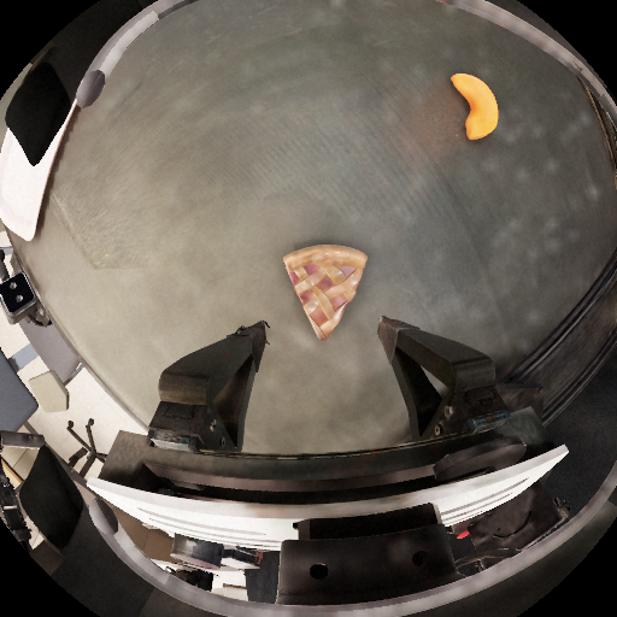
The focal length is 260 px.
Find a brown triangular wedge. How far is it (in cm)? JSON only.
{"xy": [319, 282], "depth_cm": 17.4}
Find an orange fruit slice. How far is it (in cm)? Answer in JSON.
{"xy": [475, 88], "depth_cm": 11.8}
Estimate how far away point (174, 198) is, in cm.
16.2
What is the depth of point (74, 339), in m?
0.20
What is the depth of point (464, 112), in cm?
13.9
